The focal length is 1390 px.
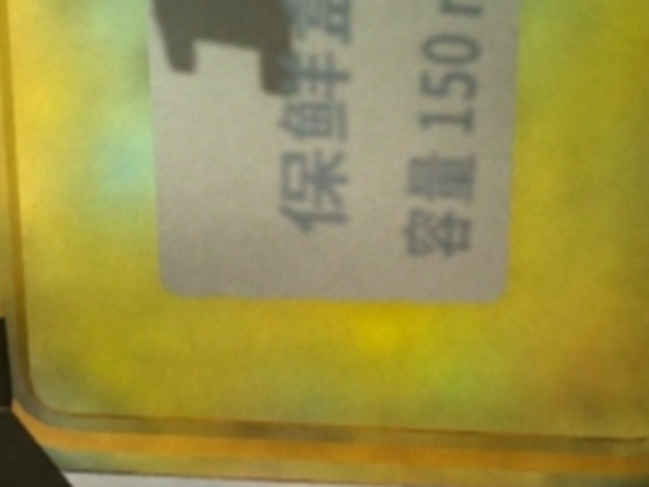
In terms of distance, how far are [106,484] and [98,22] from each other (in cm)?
12.4

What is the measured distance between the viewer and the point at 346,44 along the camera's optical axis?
11.8 centimetres

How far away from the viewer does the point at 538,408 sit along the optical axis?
0.129 metres

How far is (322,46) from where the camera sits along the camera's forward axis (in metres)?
0.118

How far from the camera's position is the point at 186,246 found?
0.125m

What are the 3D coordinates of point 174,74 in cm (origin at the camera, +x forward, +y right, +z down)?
(11.9, -1.3, -1.4)

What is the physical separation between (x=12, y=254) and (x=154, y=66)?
0.023m

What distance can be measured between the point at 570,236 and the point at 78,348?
0.046 m

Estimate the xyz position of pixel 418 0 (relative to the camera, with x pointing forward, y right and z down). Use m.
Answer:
(0.116, 0.008, -0.020)

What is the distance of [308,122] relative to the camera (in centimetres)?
12.0

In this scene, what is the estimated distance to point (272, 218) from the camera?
123 millimetres

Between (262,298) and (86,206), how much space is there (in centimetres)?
1.8

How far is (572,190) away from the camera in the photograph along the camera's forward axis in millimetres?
122

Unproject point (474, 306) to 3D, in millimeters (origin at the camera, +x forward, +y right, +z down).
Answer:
(126, 14, 6)

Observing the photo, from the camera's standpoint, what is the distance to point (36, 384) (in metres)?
0.130

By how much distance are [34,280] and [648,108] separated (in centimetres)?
5.7

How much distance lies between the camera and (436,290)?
0.125 meters
